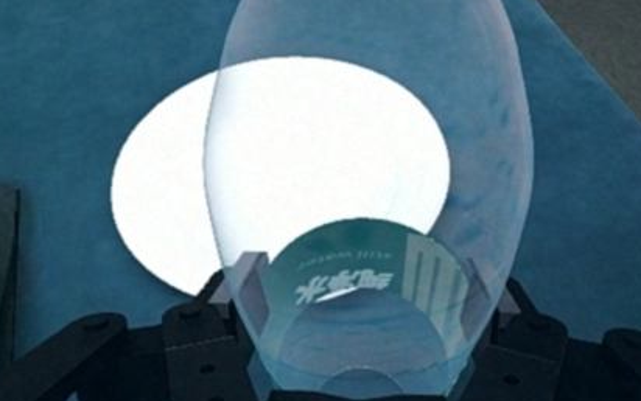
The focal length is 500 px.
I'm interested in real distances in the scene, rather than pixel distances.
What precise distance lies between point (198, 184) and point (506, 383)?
0.272m

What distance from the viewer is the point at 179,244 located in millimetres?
283

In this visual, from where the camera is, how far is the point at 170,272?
0.264 m

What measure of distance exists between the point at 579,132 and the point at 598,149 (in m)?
0.018

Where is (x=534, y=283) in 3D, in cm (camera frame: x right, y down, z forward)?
(11.8, 4.6, 26.5)

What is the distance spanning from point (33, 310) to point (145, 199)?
81mm

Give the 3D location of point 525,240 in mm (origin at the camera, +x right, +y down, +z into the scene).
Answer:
(120, 23, 283)

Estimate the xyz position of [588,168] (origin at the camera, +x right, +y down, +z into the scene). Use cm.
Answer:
(17.5, -2.1, 31.4)

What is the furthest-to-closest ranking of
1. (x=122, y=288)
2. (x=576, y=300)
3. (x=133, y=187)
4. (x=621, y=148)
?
(x=621, y=148)
(x=133, y=187)
(x=122, y=288)
(x=576, y=300)

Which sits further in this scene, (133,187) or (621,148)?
(621,148)

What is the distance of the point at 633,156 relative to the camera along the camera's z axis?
1.045 feet

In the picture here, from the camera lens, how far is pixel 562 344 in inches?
3.80

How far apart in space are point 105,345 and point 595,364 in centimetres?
9.9

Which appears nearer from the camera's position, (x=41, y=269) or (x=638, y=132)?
(x=41, y=269)

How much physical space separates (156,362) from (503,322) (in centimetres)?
7.7

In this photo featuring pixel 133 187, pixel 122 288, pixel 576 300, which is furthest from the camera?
pixel 133 187

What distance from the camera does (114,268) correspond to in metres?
0.290

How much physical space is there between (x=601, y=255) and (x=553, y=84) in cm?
15.2

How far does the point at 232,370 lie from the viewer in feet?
0.272

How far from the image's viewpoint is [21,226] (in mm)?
314

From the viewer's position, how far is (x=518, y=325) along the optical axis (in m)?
0.104

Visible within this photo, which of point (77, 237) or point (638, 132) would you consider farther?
point (638, 132)

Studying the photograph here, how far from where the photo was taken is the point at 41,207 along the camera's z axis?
32.2 cm
